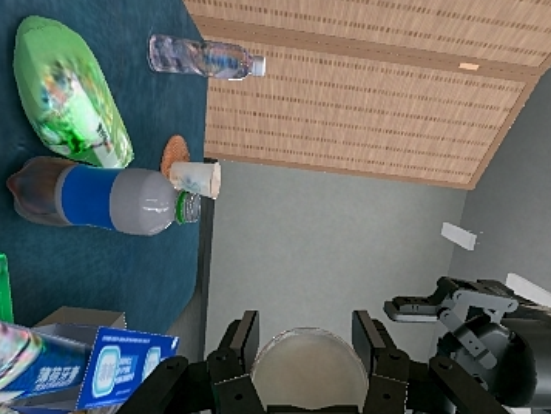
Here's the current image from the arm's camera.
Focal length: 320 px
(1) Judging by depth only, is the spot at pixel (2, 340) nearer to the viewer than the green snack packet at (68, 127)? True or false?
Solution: true
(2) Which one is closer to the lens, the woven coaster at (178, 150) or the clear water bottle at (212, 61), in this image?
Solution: the clear water bottle
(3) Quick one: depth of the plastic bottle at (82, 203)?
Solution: about 0.280 meters
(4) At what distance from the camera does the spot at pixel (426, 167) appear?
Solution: about 1.222 meters
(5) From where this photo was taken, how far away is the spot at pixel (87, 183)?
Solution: about 0.281 meters
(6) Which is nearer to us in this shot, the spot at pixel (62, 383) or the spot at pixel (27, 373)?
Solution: the spot at pixel (27, 373)
